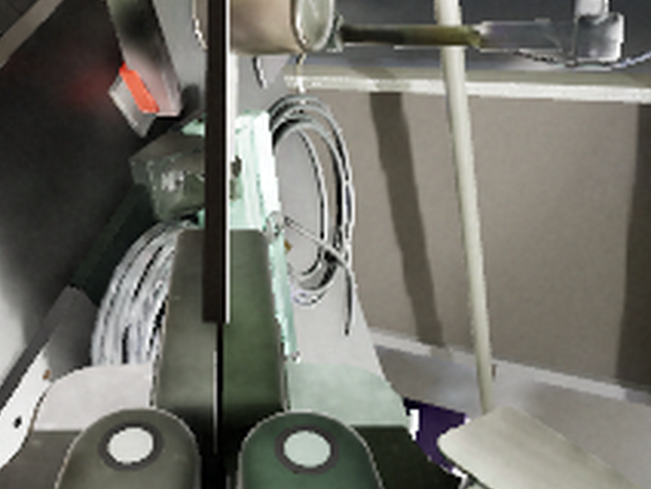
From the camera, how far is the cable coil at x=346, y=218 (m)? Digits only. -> 0.714
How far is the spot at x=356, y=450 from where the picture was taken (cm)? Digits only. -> 6.7
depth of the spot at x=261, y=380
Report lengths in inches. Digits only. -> 3.0
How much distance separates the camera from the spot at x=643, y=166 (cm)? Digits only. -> 144.2
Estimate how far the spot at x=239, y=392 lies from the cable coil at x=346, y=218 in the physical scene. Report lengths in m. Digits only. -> 0.642
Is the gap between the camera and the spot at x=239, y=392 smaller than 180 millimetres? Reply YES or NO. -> YES
